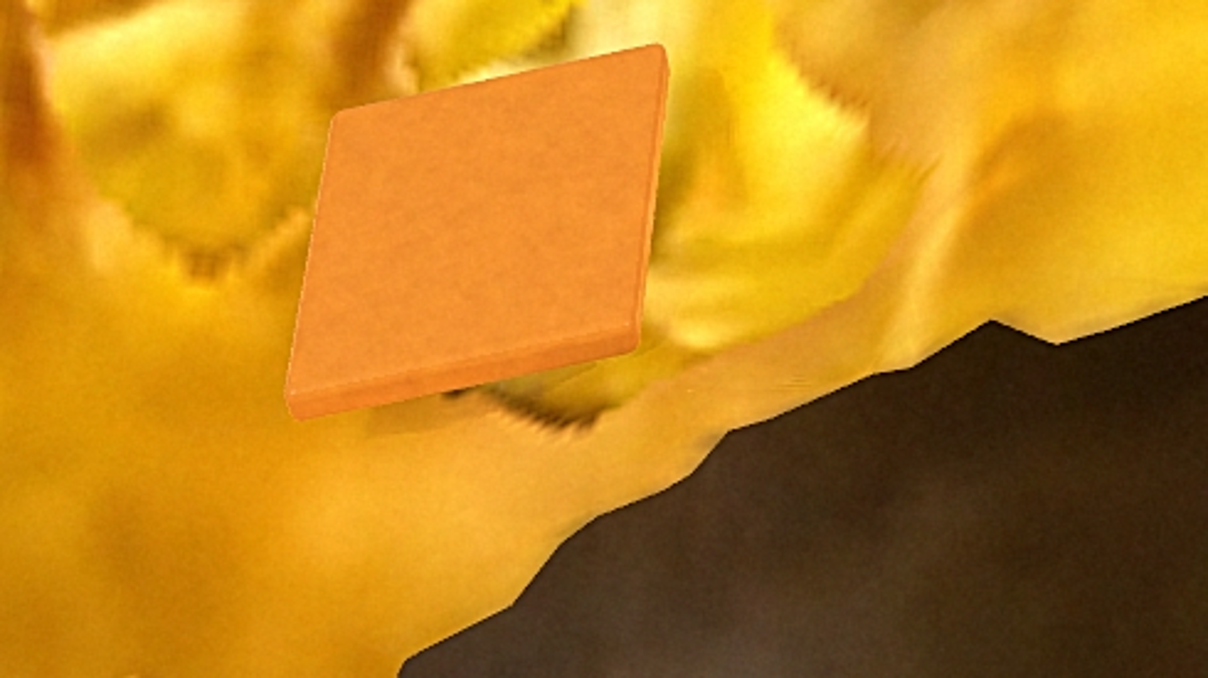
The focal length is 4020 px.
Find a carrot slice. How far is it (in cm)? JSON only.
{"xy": [514, 232], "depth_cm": 37.5}
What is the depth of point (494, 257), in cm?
37.4
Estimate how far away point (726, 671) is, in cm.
38.5
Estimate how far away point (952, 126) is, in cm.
37.1
